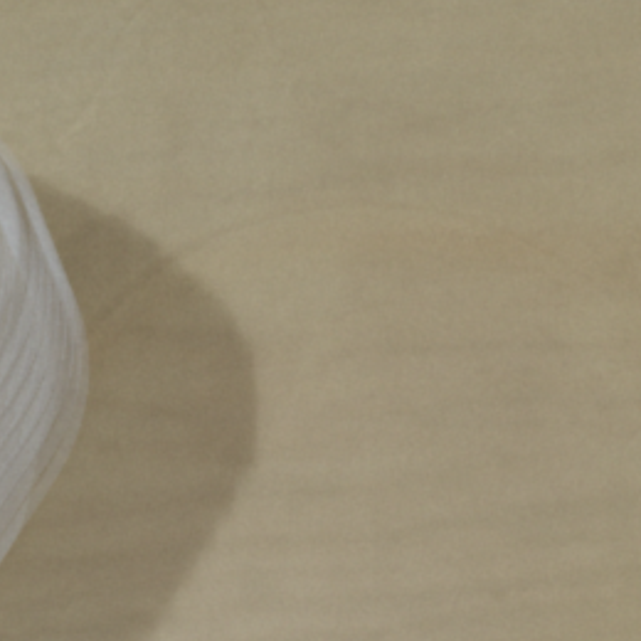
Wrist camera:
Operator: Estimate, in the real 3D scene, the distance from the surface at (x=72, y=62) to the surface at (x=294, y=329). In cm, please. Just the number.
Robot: 10.4
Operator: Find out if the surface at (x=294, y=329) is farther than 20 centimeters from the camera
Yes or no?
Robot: Yes.
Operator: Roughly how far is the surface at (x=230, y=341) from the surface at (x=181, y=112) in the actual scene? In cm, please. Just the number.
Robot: 7.1
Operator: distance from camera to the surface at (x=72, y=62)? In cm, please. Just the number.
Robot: 42.6
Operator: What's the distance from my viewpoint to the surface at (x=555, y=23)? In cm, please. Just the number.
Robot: 42.1
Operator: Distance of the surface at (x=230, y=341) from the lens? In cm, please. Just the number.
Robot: 37.9
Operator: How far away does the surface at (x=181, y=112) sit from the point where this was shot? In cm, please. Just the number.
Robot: 41.5
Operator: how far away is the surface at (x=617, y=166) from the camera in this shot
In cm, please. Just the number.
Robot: 39.6
